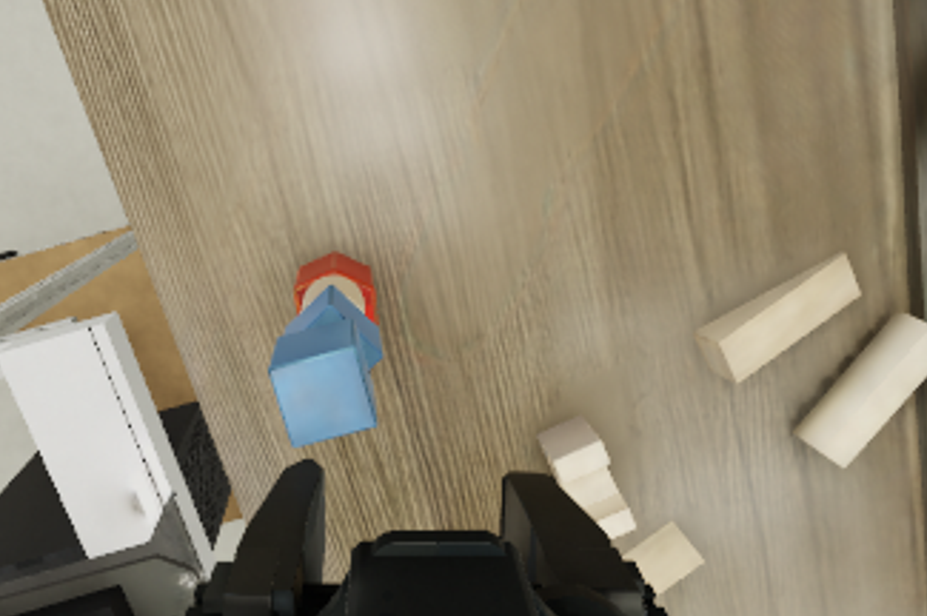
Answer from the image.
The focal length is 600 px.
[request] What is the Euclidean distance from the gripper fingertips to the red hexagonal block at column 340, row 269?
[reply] 133 millimetres.
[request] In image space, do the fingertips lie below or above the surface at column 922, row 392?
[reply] Below.
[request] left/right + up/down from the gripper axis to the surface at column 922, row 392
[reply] Right 318 millimetres, down 59 millimetres.
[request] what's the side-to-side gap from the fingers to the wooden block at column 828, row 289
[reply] Right 240 millimetres.
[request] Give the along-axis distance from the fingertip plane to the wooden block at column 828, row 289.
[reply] 172 millimetres.
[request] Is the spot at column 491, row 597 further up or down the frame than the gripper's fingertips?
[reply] Down.
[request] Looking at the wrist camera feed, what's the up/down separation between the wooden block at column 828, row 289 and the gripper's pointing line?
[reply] Up 9 millimetres.
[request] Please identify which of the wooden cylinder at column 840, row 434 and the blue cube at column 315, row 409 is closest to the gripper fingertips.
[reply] The blue cube.
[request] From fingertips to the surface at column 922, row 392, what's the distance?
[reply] 372 millimetres.
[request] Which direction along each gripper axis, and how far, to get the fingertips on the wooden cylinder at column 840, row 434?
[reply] Right 245 millimetres, down 69 millimetres, forward 152 millimetres.
